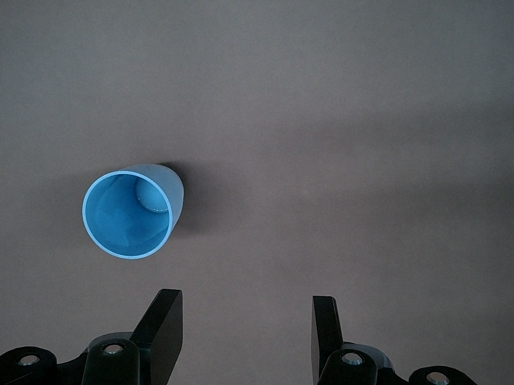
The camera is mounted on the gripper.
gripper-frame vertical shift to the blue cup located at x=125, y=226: Down 58 millimeters.
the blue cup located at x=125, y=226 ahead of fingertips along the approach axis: 294 millimeters.
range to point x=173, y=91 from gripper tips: 370 millimeters.
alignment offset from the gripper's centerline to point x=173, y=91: Left 105 millimeters, then up 70 millimeters.
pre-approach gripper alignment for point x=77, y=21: Left 200 millimeters, then up 140 millimeters.
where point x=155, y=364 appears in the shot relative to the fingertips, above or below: Below.
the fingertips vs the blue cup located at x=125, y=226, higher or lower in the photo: Lower.
